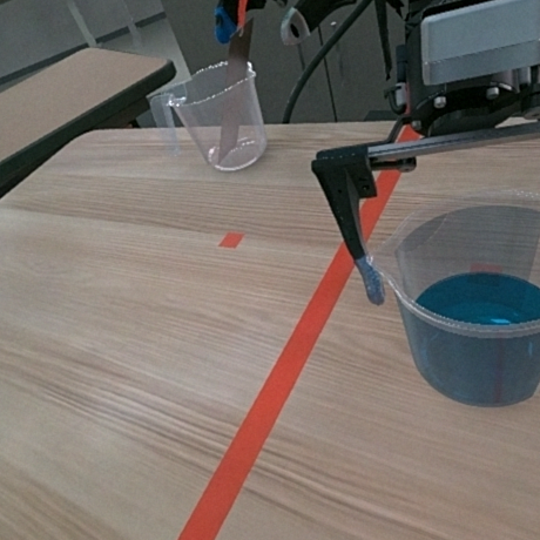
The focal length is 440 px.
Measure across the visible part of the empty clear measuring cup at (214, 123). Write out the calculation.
Physical size ≈ 11.5 cm
Edge pixels: (197, 72), (230, 171)
Apparent size = √((230 − 197)² + (171 − 72)²) = 104 px
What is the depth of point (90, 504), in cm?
27.2
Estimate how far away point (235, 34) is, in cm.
38.6
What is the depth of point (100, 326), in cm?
38.2
